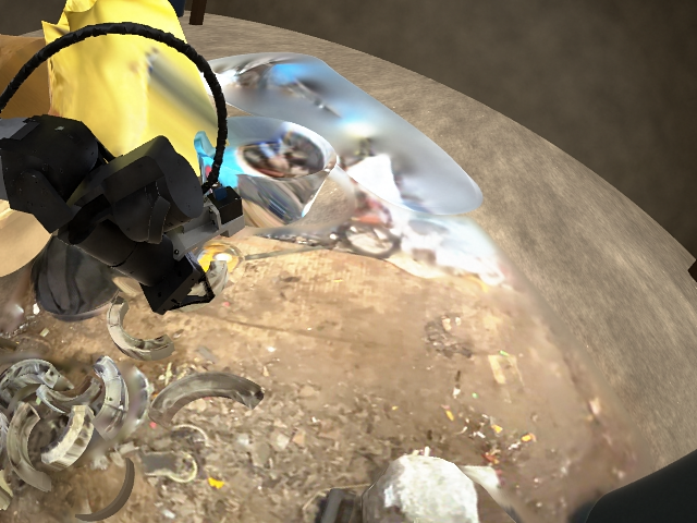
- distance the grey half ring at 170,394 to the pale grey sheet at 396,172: 76.9 centimeters
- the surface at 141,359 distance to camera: 39.1 centimeters
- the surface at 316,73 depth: 95.9 centimeters
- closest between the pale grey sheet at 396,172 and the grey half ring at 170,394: the grey half ring
